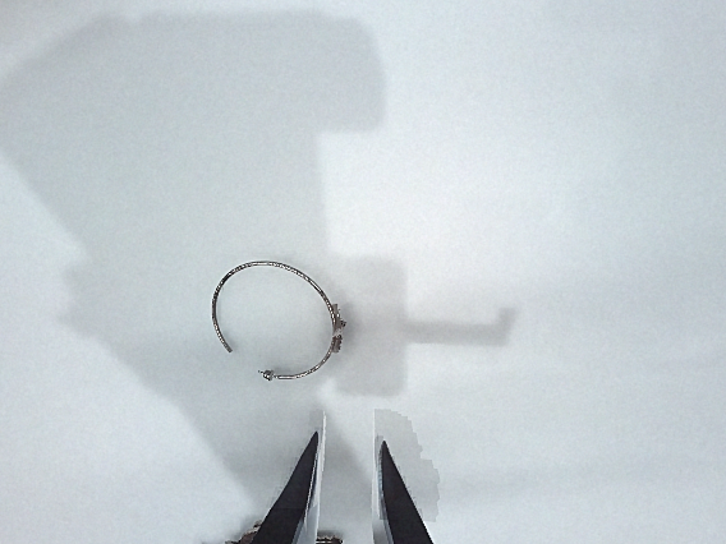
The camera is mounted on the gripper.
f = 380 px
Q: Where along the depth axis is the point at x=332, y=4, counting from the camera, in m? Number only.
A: 0.113
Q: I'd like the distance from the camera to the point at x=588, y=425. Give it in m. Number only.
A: 0.166
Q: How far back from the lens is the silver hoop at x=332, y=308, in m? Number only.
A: 0.144
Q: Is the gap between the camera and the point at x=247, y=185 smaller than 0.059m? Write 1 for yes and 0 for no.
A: 0
